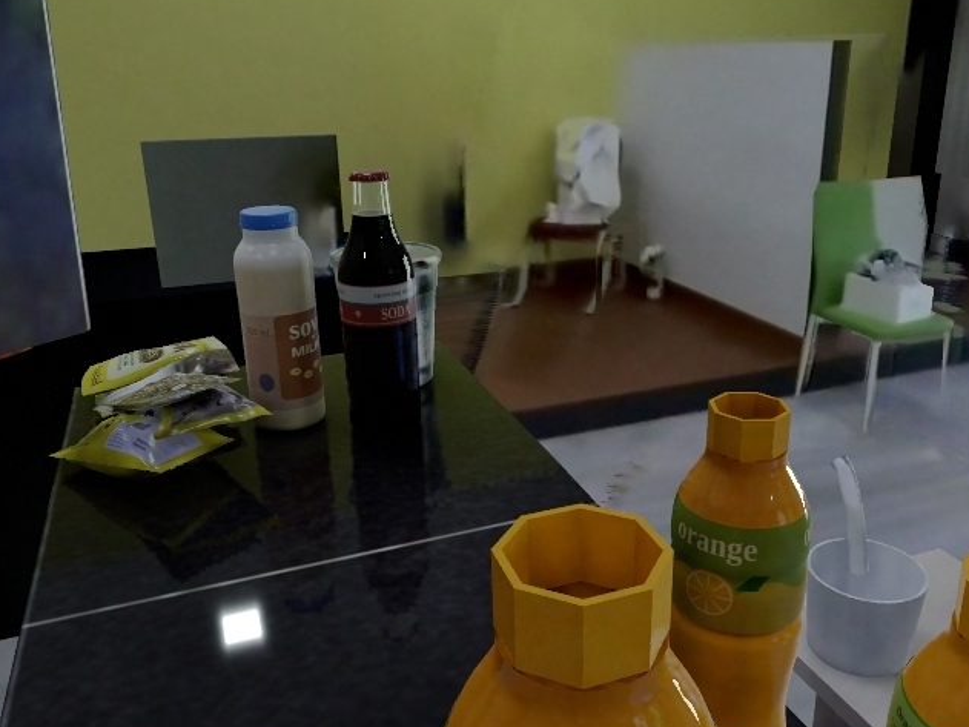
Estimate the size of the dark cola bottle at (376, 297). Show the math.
Actual span ~ 18.4 cm
Edges: (372, 183), (383, 436)
Apparent span = sqrt((383 - 372)**2 + (436 - 183)**2) = 253 px
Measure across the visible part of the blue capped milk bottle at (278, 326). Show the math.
Actual span ~ 14.9 cm
Edges: (270, 230), (288, 430)
Apparent span = sqrt((288 - 270)**2 + (430 - 230)**2) = 201 px
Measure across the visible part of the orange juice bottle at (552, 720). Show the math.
Actual span ~ 4.2 cm
Edges: (447, 720), (714, 720)
Apparent span = 714 - 447 = 267 px
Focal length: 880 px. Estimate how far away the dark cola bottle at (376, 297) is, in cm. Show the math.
Depth = focal length * actual span / apparent span = 880 * 18.4 / 253 = 64.0 cm
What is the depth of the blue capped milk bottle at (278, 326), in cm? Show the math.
Depth = focal length * actual span / apparent span = 880 * 14.9 / 201 = 65.2 cm
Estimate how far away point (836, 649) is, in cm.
104.2
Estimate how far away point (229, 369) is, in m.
0.696
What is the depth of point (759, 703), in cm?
30.3
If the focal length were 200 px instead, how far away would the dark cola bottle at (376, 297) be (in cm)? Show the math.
Depth = focal length * actual span / apparent span = 200 * 18.4 / 253 = 14.5 cm
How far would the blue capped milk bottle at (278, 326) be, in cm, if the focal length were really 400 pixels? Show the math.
Depth = focal length * actual span / apparent span = 400 * 14.9 / 201 = 29.7 cm
